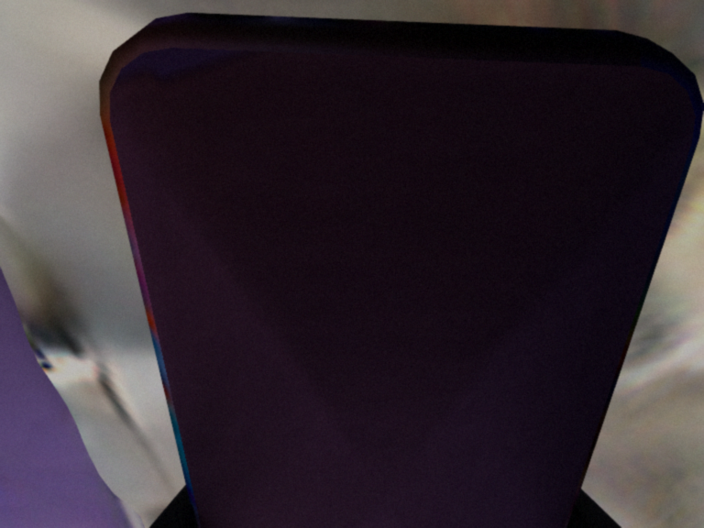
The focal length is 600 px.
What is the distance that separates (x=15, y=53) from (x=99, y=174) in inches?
1.48

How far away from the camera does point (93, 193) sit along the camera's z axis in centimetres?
18.0

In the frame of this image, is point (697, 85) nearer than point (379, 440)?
Yes

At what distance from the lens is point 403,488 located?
108mm

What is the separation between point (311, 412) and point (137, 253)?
37 millimetres

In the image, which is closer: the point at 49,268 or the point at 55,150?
the point at 55,150

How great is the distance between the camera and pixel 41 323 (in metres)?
0.218

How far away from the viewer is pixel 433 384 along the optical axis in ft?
0.309

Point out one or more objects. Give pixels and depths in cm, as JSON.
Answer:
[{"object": "black phone", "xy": [345, 199], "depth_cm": 7.6}]

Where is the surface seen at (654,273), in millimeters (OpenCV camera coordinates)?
(74, 2, 147)

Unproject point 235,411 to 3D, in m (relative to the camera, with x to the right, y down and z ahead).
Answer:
(-0.019, 0.024, 0.097)

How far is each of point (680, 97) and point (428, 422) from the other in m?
0.059

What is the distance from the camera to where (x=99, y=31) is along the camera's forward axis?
14.4cm

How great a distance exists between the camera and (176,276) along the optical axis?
83 millimetres

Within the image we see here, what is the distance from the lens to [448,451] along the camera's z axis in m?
0.103

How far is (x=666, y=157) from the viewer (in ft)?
0.240

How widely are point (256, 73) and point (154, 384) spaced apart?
0.187m

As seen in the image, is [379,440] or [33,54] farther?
[33,54]
